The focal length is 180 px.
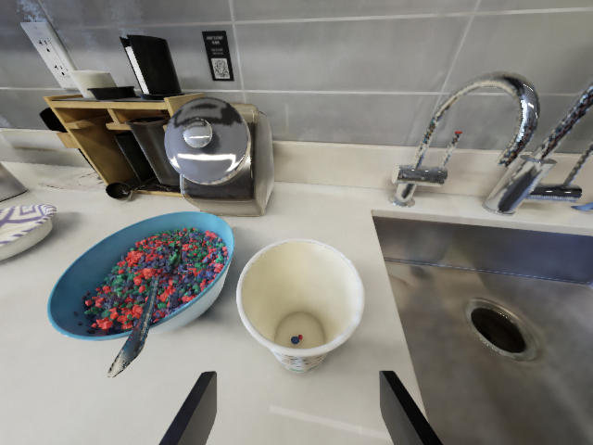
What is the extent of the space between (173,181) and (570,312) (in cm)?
90.3

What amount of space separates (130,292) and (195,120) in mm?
227

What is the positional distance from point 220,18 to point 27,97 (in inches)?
23.73

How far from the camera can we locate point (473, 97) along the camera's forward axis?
346 mm

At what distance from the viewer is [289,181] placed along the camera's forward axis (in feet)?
1.624

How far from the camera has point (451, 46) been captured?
1.018 ft

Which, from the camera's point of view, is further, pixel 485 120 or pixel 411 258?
pixel 411 258

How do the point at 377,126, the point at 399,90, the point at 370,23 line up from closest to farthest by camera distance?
1. the point at 370,23
2. the point at 399,90
3. the point at 377,126

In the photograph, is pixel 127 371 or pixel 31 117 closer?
pixel 127 371

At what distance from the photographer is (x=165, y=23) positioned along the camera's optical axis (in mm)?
349

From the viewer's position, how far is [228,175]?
26.9 centimetres

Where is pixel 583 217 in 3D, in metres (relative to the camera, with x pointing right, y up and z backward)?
(0.594, 0.011, -0.375)

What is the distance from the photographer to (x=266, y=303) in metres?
0.173

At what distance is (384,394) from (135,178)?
2.161 ft

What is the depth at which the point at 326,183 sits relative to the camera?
1.579ft

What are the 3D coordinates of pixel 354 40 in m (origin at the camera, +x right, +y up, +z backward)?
(0.104, 0.326, -0.324)

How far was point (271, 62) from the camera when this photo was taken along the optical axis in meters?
0.361
